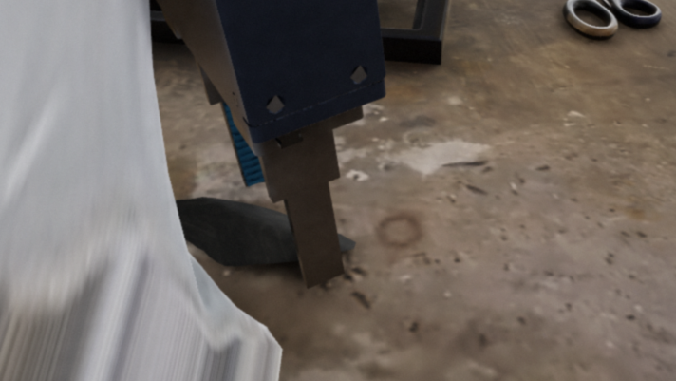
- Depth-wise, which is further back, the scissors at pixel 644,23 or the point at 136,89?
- the scissors at pixel 644,23
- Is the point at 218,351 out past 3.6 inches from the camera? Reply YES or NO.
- YES
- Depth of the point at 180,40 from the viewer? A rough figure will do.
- 20 inches
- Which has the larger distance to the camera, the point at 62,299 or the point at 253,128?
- the point at 253,128
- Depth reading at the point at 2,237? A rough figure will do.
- 4 inches
